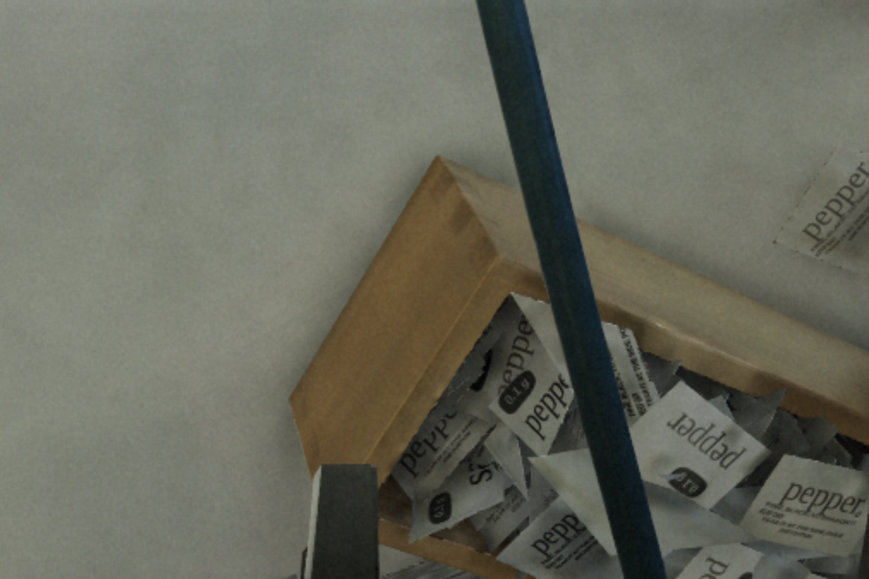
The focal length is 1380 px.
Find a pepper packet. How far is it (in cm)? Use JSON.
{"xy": [708, 438], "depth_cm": 35.8}
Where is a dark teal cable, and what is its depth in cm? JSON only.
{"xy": [620, 476], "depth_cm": 26.3}
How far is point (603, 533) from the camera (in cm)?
36.6
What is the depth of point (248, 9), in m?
0.353
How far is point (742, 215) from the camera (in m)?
0.417
